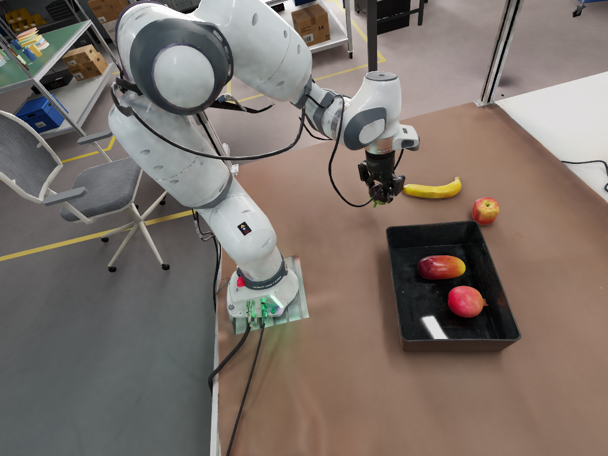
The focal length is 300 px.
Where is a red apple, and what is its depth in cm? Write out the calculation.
Location: (487, 212)
Endpoints: (485, 197), (485, 225)
Span in the image = 225 - 197 = 28 px
Actual span ~ 8.4 cm
Distance = focal length * actual span / span in the image = 300 * 8.4 / 28 = 90.0 cm
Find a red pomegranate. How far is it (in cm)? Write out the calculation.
Location: (462, 306)
Endpoints: (453, 312), (477, 290)
Span in the image = sqrt((477 - 453)**2 + (312 - 290)**2) = 33 px
Actual span ~ 7.8 cm
Distance = focal length * actual span / span in the image = 300 * 7.8 / 33 = 70.9 cm
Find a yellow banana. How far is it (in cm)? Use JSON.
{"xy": [446, 192], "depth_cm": 98.1}
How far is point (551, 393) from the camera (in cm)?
64.0
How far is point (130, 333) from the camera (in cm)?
178.9
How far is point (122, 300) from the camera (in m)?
1.954
